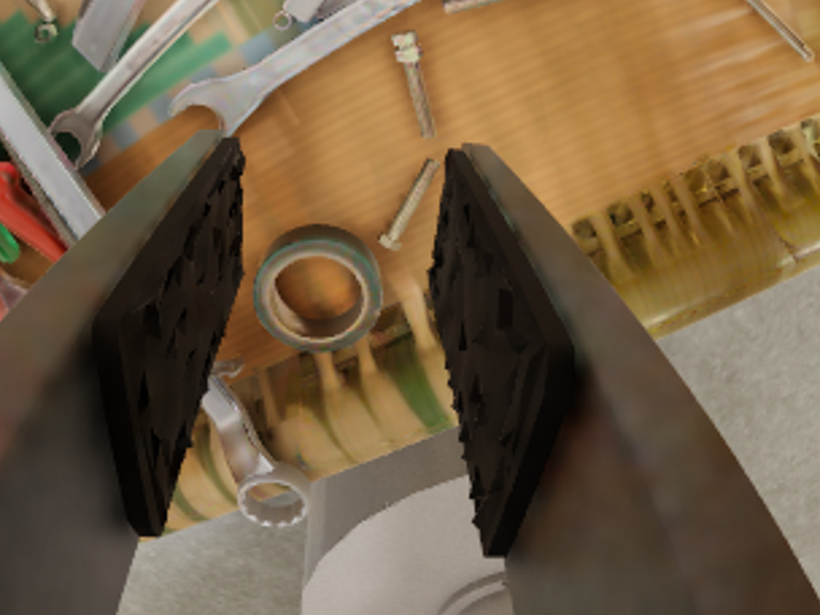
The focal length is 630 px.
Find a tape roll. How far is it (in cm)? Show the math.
Location: (333, 330)
Edges: (318, 224), (318, 353)
Size in the image = 353 - 224 = 129 px
Physical size: about 5.3 cm
Distance from the camera = focal length * physical size / size in the image = 630 * 5.3 / 129 = 25.9 cm
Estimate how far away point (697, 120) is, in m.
0.207
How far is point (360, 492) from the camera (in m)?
0.629
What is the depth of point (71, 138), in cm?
22.6
